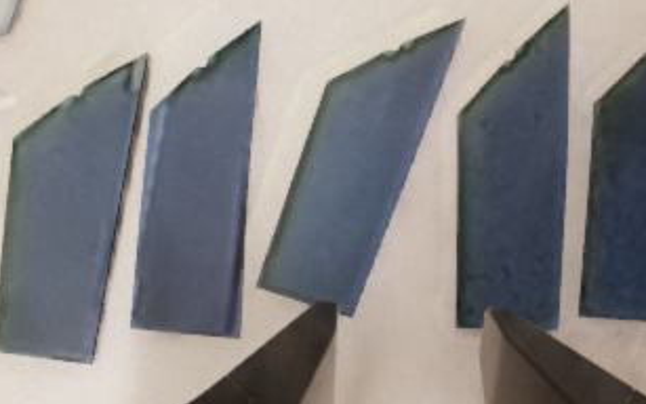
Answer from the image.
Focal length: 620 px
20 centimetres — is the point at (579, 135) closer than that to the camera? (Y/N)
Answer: Y.
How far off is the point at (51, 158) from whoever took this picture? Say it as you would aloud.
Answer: Fourteen centimetres.
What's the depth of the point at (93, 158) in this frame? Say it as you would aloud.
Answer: Fourteen centimetres.
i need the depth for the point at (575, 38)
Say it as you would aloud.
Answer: Fourteen centimetres.
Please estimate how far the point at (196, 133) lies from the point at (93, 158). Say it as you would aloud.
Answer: Two centimetres.
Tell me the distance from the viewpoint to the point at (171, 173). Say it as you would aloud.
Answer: Fourteen centimetres.
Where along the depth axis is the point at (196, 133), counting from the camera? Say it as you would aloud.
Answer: Fourteen centimetres.
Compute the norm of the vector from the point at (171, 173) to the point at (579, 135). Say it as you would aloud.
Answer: Nine centimetres.
